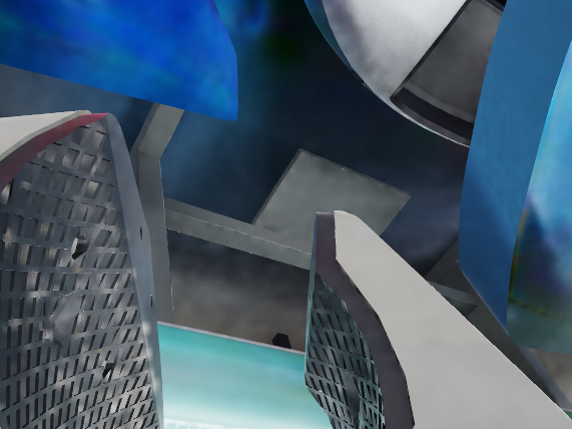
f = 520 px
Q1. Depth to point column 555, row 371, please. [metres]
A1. I'd say 1.761m.

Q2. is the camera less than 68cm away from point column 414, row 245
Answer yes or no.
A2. no

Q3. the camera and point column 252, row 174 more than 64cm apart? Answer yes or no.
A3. yes

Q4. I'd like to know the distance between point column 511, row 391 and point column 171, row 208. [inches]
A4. My estimate is 31.3in.

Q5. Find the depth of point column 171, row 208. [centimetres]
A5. 81.8cm from the camera.

